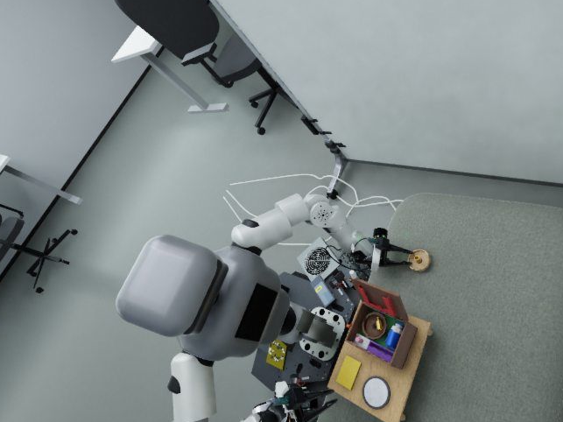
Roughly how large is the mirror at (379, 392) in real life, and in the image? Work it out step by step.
True span ≈ 7.1 cm
Edges: (362, 392), (390, 392)
Span in the image = 390 - 362 = 28 px
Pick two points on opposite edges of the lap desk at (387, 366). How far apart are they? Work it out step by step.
True span ≈ 20.6 cm
Edges: (341, 349), (414, 376)
Span in the image = sqrt((414 - 341)^2 + (376 - 349)^2) = 78 px
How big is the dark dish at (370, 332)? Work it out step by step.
True span ≈ 6.6 cm
Edges: (365, 316), (384, 335)
Span in the image = sqrt((384 - 365)^2 + (335 - 316)^2) = 27 px
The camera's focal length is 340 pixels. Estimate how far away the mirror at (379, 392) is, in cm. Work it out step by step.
Depth = focal length * true span / span in the image = 340 * 7.1 / 28 = 86.2 cm
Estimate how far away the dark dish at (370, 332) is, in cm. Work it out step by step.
Depth = focal length * true span / span in the image = 340 * 6.6 / 27 = 83.1 cm
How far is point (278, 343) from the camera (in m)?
1.395
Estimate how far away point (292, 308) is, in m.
1.068
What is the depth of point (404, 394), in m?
0.791
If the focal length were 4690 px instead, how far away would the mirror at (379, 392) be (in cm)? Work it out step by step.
Depth = focal length * true span / span in the image = 4690 * 7.1 / 28 = 1189.2 cm
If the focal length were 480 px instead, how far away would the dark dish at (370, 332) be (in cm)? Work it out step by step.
Depth = focal length * true span / span in the image = 480 * 6.6 / 27 = 117.3 cm
